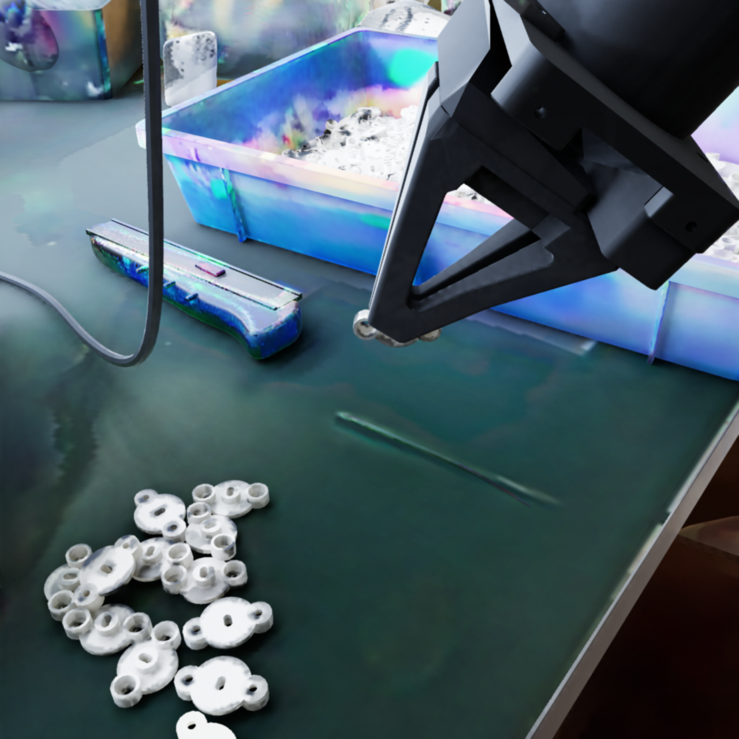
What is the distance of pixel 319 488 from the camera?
0.315 metres

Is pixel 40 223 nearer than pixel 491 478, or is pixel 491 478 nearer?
pixel 491 478

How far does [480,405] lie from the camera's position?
35.4cm

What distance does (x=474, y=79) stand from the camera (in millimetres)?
194

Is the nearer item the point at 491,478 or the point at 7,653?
the point at 7,653

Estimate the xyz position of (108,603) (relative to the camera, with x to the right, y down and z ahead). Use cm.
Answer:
(-8.8, 7.9, 27.2)

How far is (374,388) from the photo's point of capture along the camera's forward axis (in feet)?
1.195

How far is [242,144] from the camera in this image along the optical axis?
524 millimetres

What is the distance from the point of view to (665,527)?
0.298 metres

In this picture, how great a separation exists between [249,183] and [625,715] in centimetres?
45.9

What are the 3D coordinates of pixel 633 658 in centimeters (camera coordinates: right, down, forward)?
(18.1, 19.8, 55.0)

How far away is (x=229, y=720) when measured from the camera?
0.238 meters

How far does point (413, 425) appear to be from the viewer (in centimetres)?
34.4

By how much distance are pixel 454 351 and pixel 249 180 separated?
153 millimetres

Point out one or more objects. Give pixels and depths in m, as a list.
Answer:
- blue utility knife (204, 295): 0.398 m
- white disc (232, 500): 0.303 m
- dark grey cable (154, 217): 0.236 m

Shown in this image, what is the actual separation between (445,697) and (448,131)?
0.164 m

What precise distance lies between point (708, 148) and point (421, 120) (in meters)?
0.369

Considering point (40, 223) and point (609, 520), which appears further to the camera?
point (40, 223)
